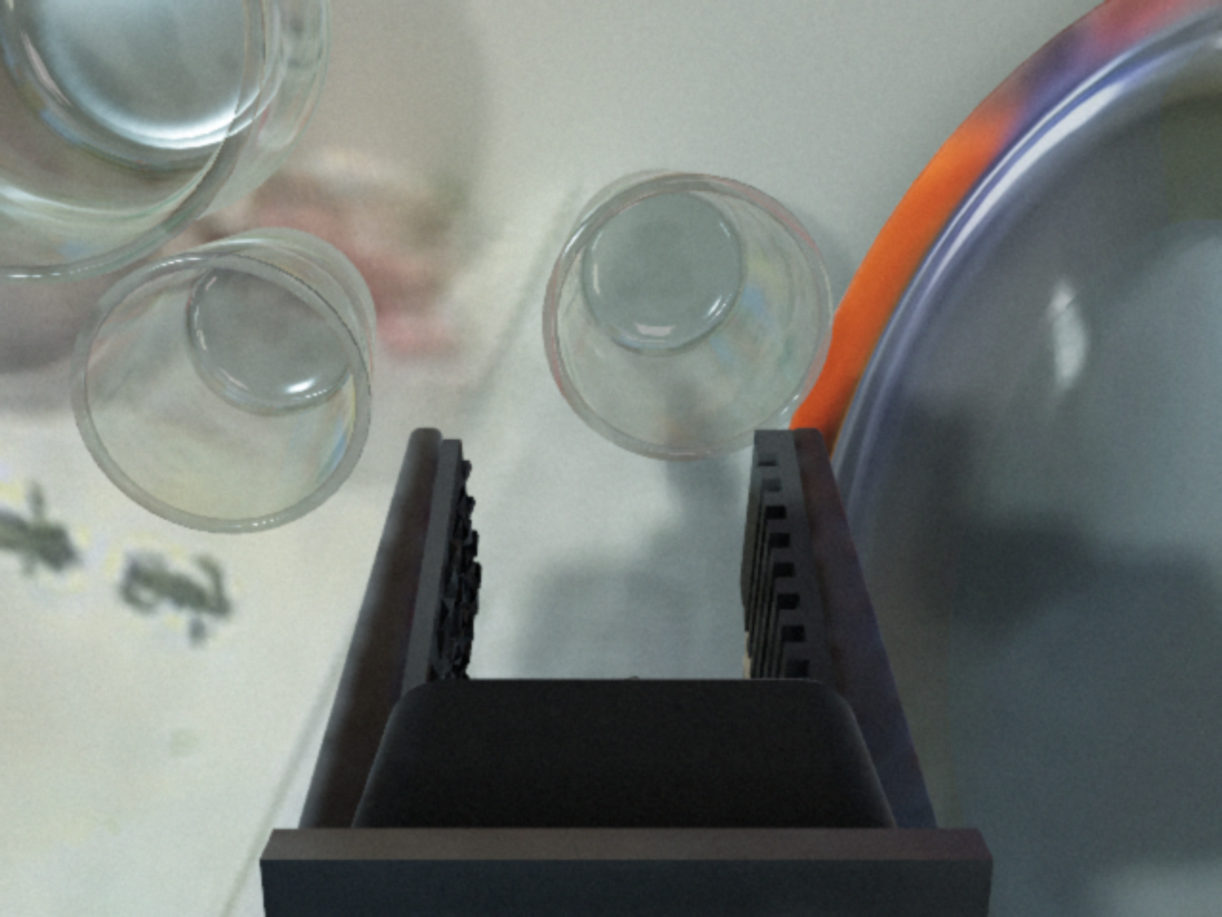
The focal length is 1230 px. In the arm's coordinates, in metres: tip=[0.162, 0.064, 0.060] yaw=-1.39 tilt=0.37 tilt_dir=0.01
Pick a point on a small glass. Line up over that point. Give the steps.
Small glass: at (659, 321)
Where the gripper would land: (578, 307)
Error right in the image ≈ 0.016 m
Error up in the image ≈ -0.005 m
Image right, in the arm's axes = (cos(yaw), sin(yaw)) = (cos(-1.39), sin(-1.39)) = (0.180, -0.984)
Image up, in the arm's axes = (-sin(yaw), cos(yaw)) = (0.984, 0.180)
Move = error right * image right + error up * image up = 0.016 * (0.180, -0.984) + (-0.005) * (0.984, 0.180) = (-0.002, -0.017) m
Target = tip + move = (0.162, 0.064) + (-0.002, -0.017) = (0.160, 0.047) m
Length of the move = sqrt((-0.002)^2 + (-0.017)^2) = 0.017 m
Lined up before the move (within 0.02 m)? 0.017 < 0.02, so yes
